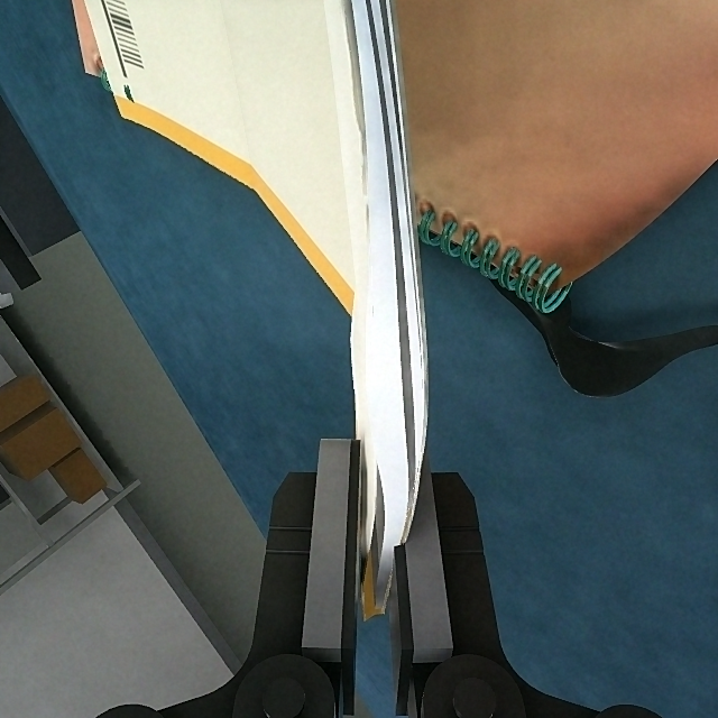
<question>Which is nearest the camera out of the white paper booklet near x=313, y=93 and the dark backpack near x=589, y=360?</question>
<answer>The white paper booklet.</answer>
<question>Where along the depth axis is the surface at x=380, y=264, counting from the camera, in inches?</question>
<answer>2.4 in.</answer>
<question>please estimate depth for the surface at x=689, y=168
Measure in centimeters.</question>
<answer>12.0 cm.</answer>
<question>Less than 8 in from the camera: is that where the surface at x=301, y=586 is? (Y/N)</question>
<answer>Y.</answer>
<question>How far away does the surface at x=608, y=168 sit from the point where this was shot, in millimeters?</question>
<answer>131 mm.</answer>
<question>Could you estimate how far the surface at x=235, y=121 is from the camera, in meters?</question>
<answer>0.194 m.</answer>
